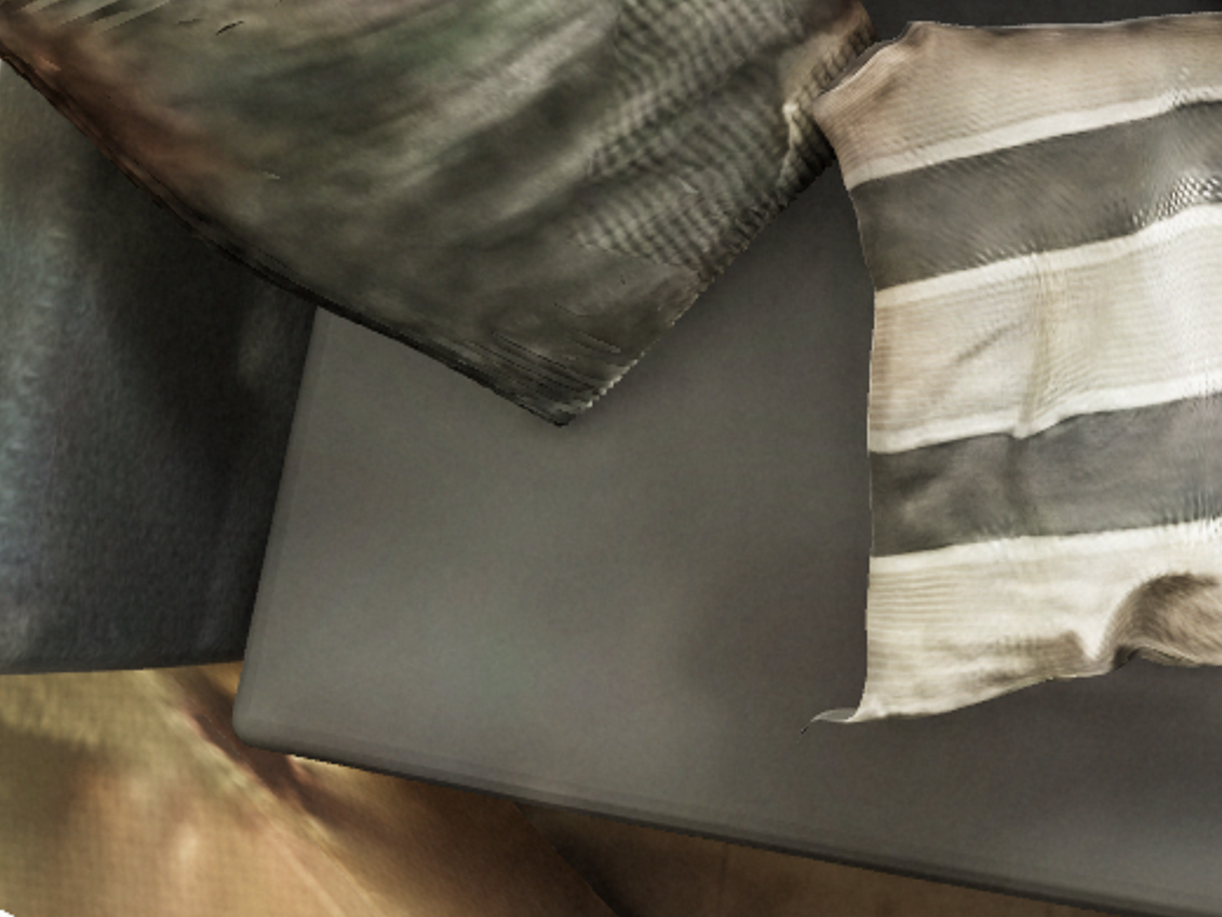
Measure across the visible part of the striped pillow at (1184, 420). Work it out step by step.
True size ~ 37.4 cm
Edge pixels: (1166, 16), (1196, 664)
Size in pixels = sqrt((1196 - 1166)**2 + (664 - 16)**2) = 649 px
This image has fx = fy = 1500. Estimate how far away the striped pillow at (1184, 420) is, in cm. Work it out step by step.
Distance from the camera = focal length * true size / size in pixels = 1500 * 37.4 / 649 = 86.4 cm
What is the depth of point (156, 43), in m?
0.896
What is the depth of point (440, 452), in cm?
114.4
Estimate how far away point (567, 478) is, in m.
1.110
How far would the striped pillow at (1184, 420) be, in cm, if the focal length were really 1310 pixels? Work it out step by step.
Distance from the camera = focal length * true size / size in pixels = 1310 * 37.4 / 649 = 75.5 cm
